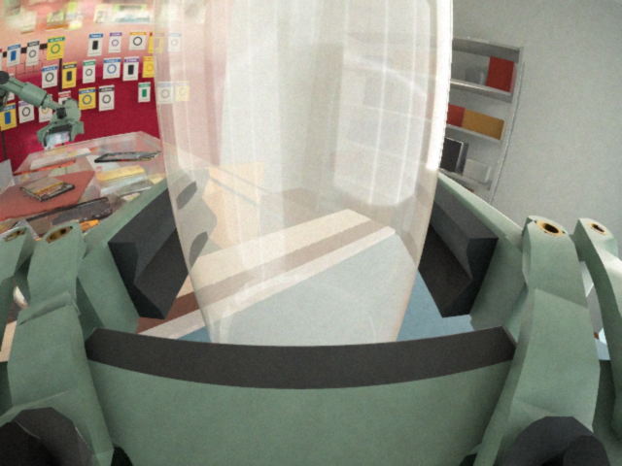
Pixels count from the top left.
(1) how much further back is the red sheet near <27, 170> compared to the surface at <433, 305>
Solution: Roughly 8.6 inches farther from the camera.
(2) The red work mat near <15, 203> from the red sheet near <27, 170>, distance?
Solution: About 10.3 inches apart.
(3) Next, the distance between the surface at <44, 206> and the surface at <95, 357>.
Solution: 18.5 inches
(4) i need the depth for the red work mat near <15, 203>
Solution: About 11.0 inches.
